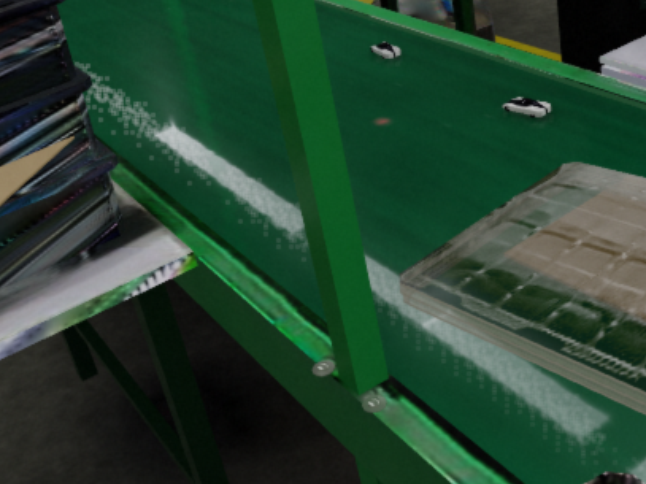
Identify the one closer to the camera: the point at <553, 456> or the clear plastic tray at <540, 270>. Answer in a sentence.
Out of the point at <553, 456> and the clear plastic tray at <540, 270>, closest to the camera is the point at <553, 456>.

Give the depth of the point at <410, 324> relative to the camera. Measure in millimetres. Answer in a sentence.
The point at <410, 324> appears at a camera distance of 1056 mm.

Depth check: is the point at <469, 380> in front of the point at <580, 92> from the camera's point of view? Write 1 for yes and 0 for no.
1

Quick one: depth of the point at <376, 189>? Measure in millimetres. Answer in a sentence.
The range from the camera to the point at <376, 189> is 1325 mm.

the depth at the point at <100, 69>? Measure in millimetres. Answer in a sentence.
Measured from the camera, the point at <100, 69> is 1970 mm away.

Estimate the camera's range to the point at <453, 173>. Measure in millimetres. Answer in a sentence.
Seen from the camera, the point at <453, 173> lies at a depth of 1322 mm.

